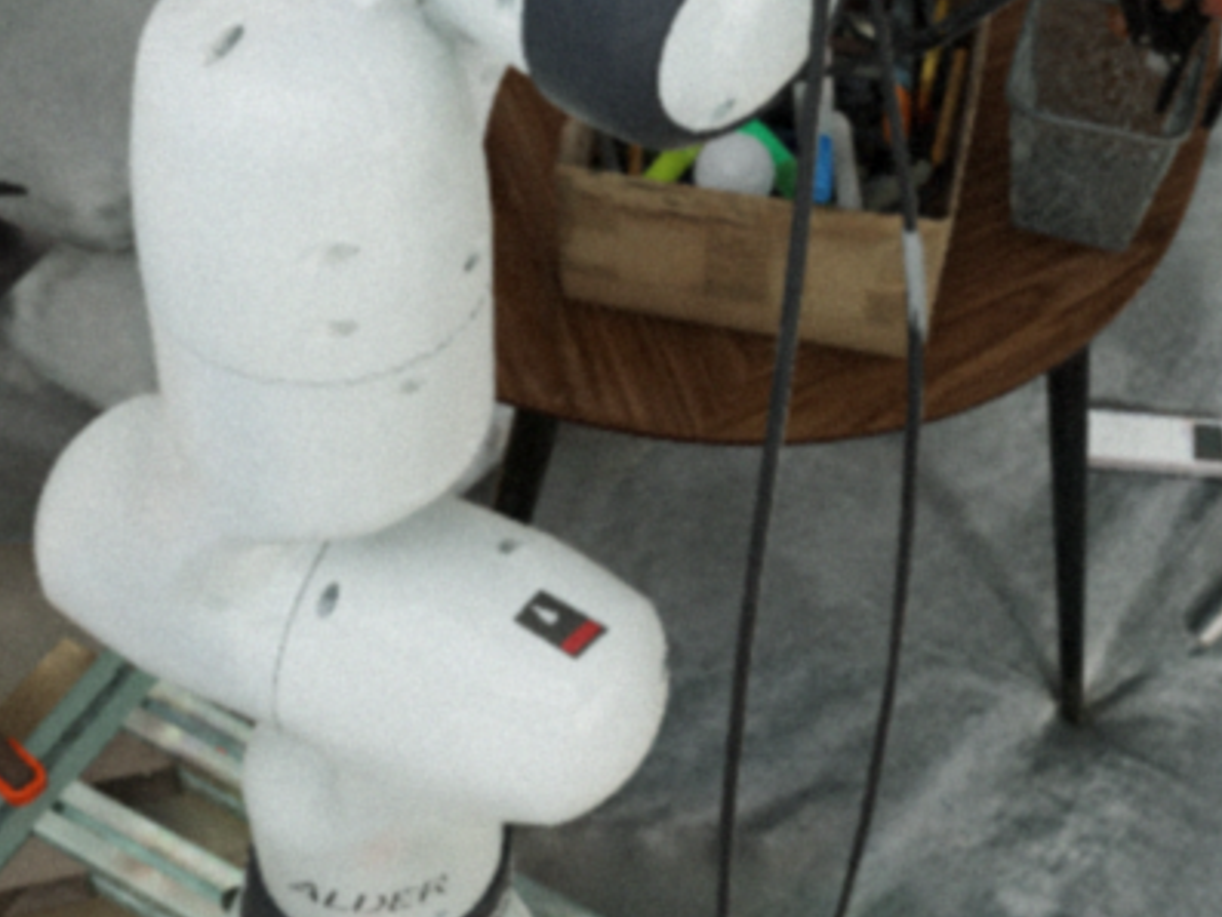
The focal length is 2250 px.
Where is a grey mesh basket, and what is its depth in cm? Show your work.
Position in the image: (1088, 216)
Edge pixels: (1006, 97), (1183, 141)
Apparent size = sqrt((1183 - 1006)**2 + (141 - 97)**2) = 182 px
Actual size ~ 9.4 cm
Distance = focal length * actual size / apparent size = 2250 * 9.4 / 182 = 116.2 cm
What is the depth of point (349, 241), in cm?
65.0
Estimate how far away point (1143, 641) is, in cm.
169.2
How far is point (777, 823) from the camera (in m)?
1.56
